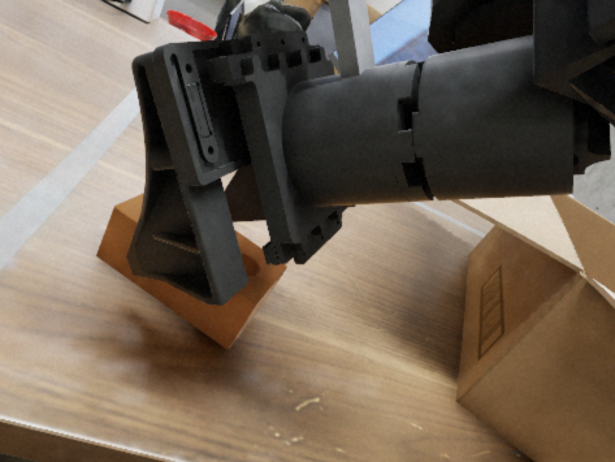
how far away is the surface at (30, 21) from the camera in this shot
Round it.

50 cm

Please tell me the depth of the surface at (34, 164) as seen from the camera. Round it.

32 cm

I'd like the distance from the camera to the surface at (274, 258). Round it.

20 cm

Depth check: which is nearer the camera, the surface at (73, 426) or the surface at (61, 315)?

the surface at (73, 426)

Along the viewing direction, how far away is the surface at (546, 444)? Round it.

33 cm

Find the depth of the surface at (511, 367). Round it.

32 cm

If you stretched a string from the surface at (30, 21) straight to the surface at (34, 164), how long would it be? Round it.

29 cm

